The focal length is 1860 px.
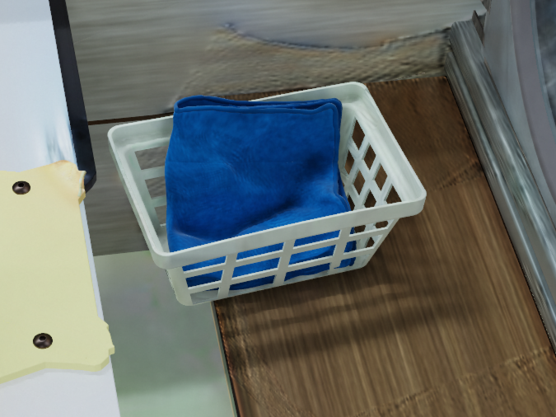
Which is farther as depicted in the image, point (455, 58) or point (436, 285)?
point (455, 58)

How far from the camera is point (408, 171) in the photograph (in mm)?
981

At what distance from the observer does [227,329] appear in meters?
0.979

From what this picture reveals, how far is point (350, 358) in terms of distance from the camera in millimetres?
968

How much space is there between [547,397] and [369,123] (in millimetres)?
181

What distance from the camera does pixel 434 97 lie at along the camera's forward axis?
1.117m

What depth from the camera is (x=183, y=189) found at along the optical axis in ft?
3.259

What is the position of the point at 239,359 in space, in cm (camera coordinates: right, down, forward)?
(-2.0, 7.9, 96.4)

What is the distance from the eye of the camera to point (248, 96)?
111.2 centimetres

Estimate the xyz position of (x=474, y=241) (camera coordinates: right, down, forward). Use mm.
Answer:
(109, 19, 1032)

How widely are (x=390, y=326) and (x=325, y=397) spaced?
6.1 cm

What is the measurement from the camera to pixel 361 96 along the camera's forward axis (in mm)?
1028

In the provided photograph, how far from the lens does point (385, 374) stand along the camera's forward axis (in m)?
0.961

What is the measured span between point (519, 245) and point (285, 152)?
139 millimetres

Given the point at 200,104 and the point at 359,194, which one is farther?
the point at 359,194

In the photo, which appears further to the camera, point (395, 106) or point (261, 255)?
point (395, 106)

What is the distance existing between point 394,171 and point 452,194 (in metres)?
0.078
